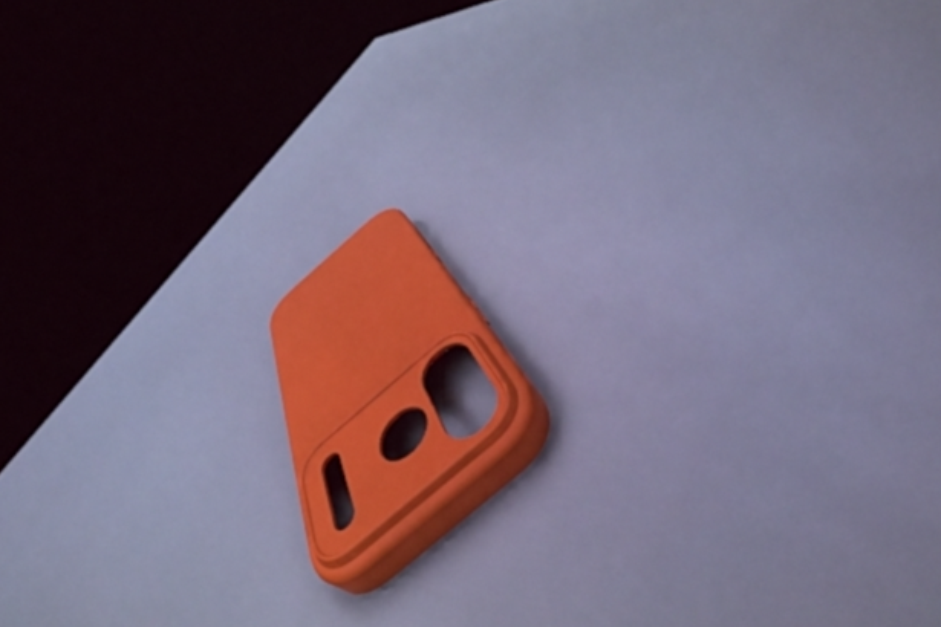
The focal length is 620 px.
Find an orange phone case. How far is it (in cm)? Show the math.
Position in the image: (380, 363)
Edge pixels: (293, 465), (485, 318)
Size in the image = √((485 − 293)² + (465 − 318)²) = 242 px
Real size ≈ 7.5 cm
Depth = focal length × real size ÷ size in the image = 620 × 7.5 ÷ 242 = 19.2 cm
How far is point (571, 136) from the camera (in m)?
0.24
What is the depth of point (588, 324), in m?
0.17
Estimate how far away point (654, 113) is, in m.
0.21
